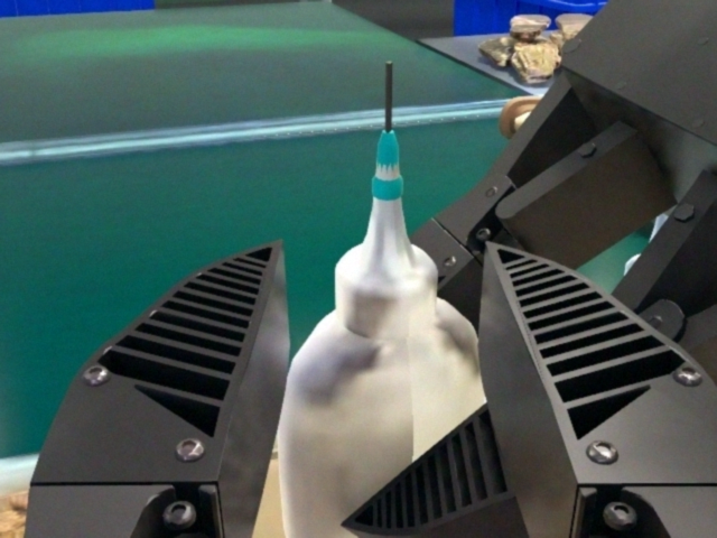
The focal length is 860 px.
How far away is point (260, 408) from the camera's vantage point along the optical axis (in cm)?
13.2

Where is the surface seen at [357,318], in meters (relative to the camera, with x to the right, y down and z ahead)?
(0.000, 0.010, 0.169)

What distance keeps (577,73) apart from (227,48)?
0.933 metres

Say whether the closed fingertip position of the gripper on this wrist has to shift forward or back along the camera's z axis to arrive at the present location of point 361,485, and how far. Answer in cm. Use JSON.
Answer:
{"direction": "forward", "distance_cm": 2.2}

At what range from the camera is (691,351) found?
163 mm

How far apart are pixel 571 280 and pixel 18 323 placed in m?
0.355

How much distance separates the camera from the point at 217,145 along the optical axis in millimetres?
702

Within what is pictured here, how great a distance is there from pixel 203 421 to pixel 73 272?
1.293 feet

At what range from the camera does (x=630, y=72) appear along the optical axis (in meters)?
0.193

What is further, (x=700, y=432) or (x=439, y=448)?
(x=439, y=448)

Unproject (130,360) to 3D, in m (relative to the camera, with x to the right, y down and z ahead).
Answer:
(-0.033, 0.013, 0.124)

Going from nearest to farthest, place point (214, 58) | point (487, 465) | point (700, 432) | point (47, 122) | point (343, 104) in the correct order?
point (700, 432) → point (487, 465) → point (47, 122) → point (343, 104) → point (214, 58)

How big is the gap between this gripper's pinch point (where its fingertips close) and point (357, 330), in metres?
0.012

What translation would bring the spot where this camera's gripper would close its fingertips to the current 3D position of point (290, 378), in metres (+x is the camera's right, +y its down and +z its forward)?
(-0.019, 0.016, 0.016)

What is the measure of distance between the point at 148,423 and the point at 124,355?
0.055 feet

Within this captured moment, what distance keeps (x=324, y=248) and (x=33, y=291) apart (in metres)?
0.164

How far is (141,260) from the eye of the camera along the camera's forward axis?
0.498 m

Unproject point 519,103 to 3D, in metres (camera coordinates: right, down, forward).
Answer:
(0.120, -0.123, 0.643)

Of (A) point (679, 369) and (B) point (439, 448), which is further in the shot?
(B) point (439, 448)

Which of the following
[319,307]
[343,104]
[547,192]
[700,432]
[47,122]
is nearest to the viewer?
[700,432]

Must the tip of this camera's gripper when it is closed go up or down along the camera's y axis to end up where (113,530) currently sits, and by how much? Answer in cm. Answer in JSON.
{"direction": "down", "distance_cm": 2.3}

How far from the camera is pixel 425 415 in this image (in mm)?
180

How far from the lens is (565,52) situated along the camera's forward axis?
21.0 centimetres

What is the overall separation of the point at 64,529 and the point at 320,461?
9.0 cm

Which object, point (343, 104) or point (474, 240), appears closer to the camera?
point (474, 240)

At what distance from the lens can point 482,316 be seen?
0.522 feet

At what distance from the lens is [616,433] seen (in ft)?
0.356
